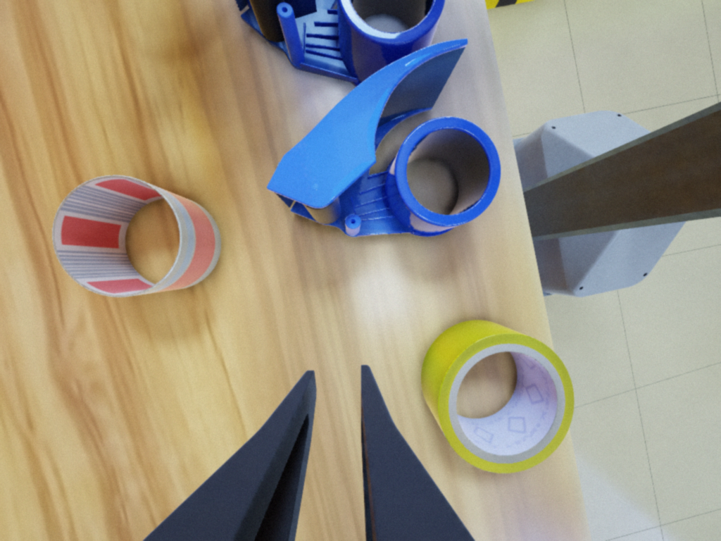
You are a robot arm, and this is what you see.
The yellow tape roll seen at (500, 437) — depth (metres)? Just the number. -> 0.188
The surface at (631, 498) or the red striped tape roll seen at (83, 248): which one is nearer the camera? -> red striped tape roll seen at (83, 248)
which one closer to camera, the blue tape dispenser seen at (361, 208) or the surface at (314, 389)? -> surface at (314, 389)
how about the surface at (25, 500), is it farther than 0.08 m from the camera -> yes
